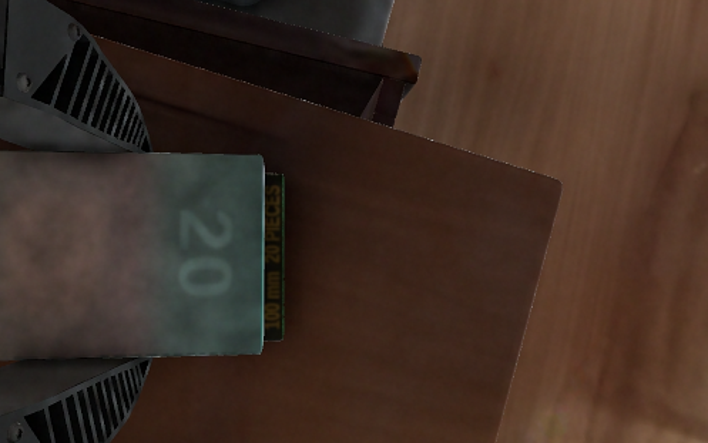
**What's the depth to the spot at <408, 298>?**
Roughly 24 centimeters from the viewpoint.

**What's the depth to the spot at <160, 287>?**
Roughly 17 centimeters from the viewpoint.

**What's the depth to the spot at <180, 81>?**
Roughly 23 centimeters from the viewpoint.

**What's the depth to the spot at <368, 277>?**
Roughly 23 centimeters from the viewpoint.

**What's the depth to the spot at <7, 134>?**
Roughly 15 centimeters from the viewpoint.

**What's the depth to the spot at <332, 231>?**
Roughly 23 centimeters from the viewpoint.

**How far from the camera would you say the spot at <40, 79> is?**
The depth is 13 centimeters.

